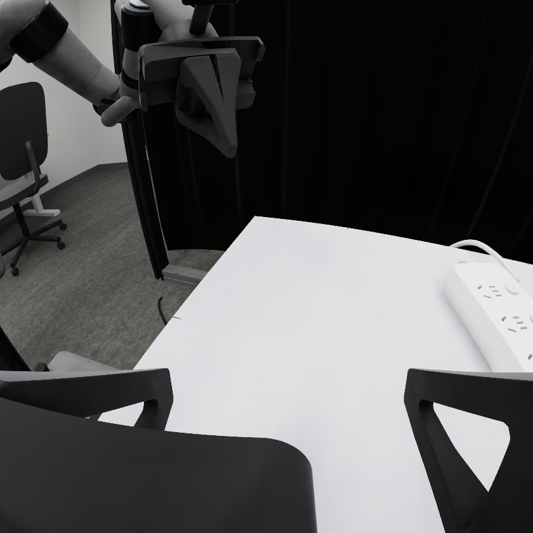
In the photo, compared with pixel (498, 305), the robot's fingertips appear lower.
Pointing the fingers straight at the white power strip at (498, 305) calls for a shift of 0.176 metres right and 0.002 metres up.
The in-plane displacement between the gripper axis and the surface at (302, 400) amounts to 0.009 metres right and 0.052 metres down.
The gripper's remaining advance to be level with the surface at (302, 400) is 0.079 metres.
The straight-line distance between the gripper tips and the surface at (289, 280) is 0.197 metres.
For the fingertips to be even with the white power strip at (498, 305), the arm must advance 0.117 metres.
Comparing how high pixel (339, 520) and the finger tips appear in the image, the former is lower.
